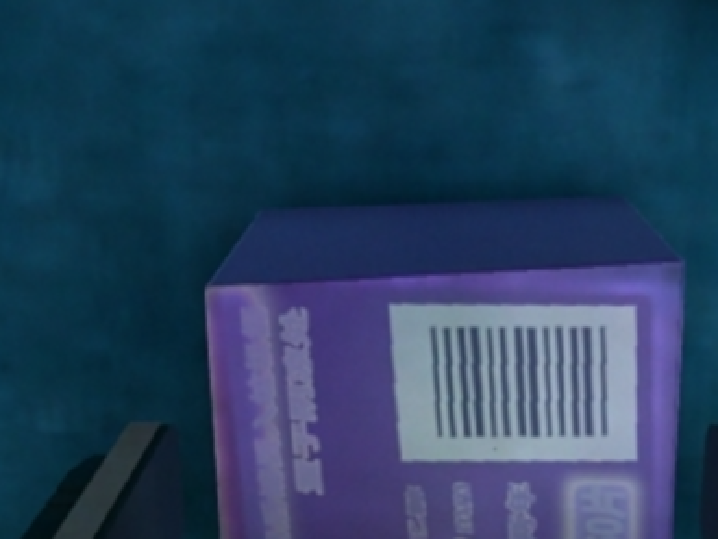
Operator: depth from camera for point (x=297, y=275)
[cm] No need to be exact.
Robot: Looking through the camera, point (x=297, y=275) is about 14 cm away.
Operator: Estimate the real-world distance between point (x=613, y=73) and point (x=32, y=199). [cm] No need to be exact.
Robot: Straight-line distance, point (x=613, y=73) to point (x=32, y=199): 11 cm.
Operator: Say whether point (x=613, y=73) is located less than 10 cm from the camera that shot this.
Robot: no
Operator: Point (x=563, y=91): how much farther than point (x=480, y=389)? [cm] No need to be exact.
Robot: The camera's distance to point (x=563, y=91) is greater than its distance to point (x=480, y=389) by 3 cm.
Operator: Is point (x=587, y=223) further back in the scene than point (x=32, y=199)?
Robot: no
